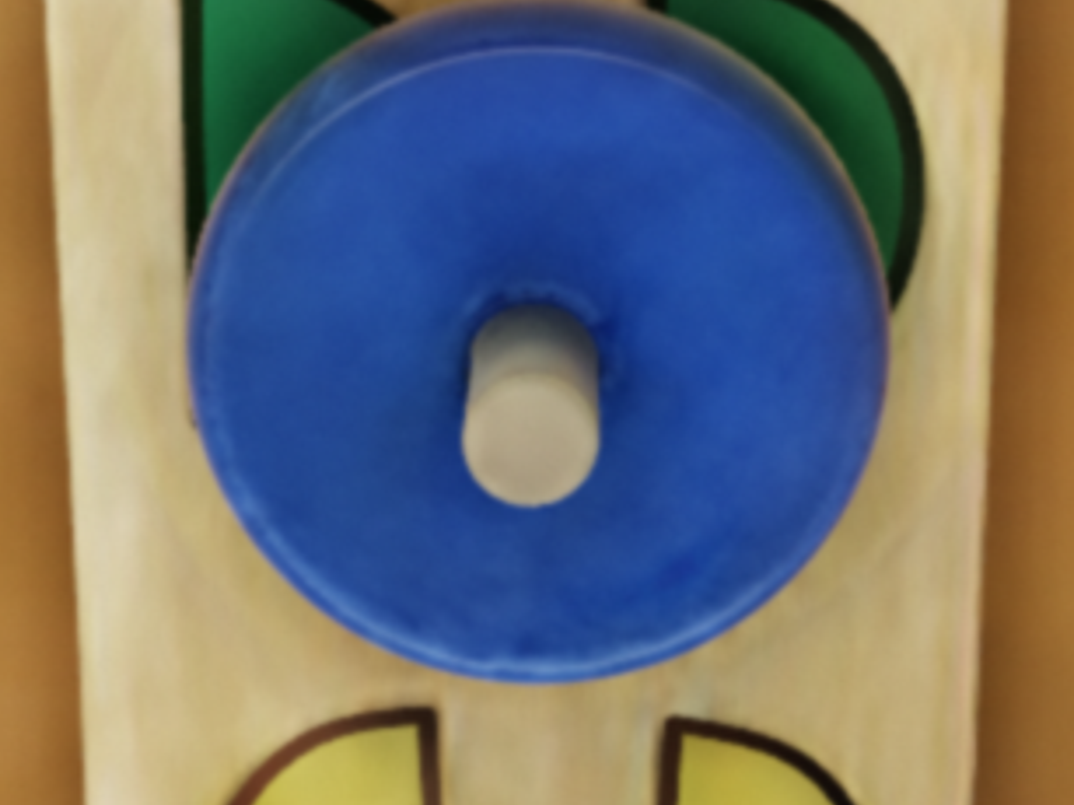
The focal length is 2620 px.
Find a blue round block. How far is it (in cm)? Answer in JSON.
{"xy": [491, 120], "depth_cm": 13.5}
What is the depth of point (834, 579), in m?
0.153
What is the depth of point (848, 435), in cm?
14.0
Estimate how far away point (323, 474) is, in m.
0.140
